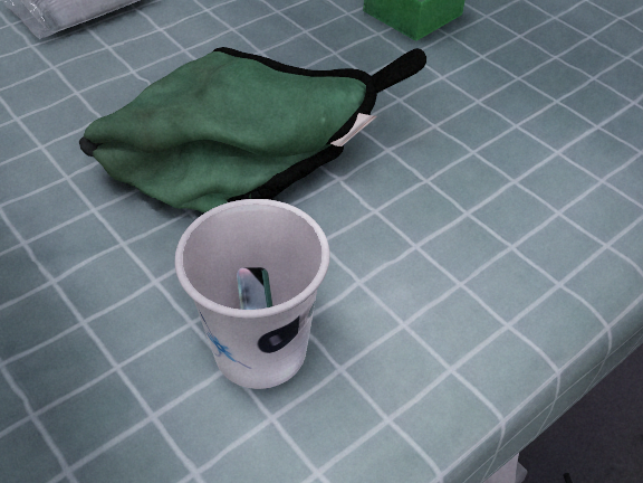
Q: Where along the depth axis is the surface at (275, 105), counting from the camera (centimeters)? Leave out the unit.
A: 48.2
Q: Where along the depth axis is the crumpled green towel located at (203, 148), counting from the camera (centimeters)? Leave out the unit.
A: 49.0
Q: Where along the depth axis is the surface at (2, 395), counting from the camera (centimeters)? Leave out the unit.
A: 39.6
Q: Where along the depth axis is the surface at (366, 256), counting from the camera (centimeters)? Leave out the unit.
A: 46.7
Q: Where along the depth axis is the surface at (608, 319), counting from the camera (centimeters)? Leave out the unit.
A: 43.8
Q: Where along the depth axis is the surface at (213, 327), counting from the camera (centimeters)? Leave out the unit.
A: 35.8
